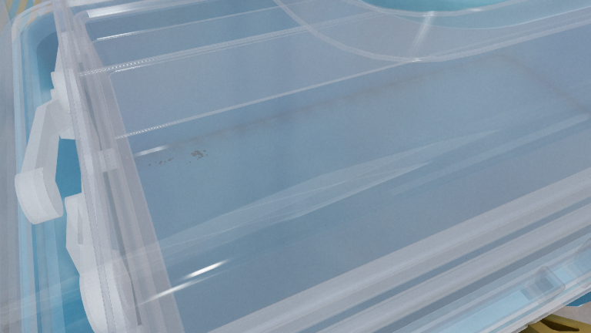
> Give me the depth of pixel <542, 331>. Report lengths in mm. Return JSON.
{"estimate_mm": 78}
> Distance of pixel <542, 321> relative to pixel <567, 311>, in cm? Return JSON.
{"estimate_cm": 21.6}
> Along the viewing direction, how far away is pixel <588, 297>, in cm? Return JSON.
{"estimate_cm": 9.5}
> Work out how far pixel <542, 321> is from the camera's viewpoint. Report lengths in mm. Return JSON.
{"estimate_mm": 85}
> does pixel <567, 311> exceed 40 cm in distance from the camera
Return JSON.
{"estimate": false}
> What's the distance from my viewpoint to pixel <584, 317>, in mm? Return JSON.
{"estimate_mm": 255}
